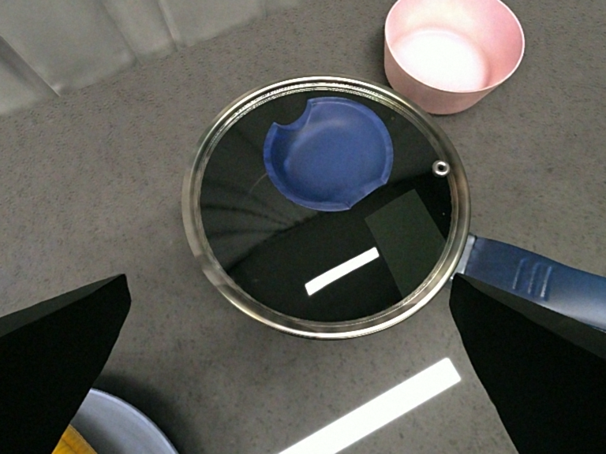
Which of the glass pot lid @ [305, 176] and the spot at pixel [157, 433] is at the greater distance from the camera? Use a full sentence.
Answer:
Of the pair the glass pot lid @ [305, 176] and the spot at pixel [157, 433], the one farther out is the spot at pixel [157, 433].
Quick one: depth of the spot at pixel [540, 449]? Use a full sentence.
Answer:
The camera is separated from the spot at pixel [540, 449] by 64 mm.
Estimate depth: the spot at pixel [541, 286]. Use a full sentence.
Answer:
Measured from the camera, the spot at pixel [541, 286] is 192 mm away.
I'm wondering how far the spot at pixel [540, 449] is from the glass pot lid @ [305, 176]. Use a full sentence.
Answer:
From the glass pot lid @ [305, 176] to the spot at pixel [540, 449] it is 135 mm.
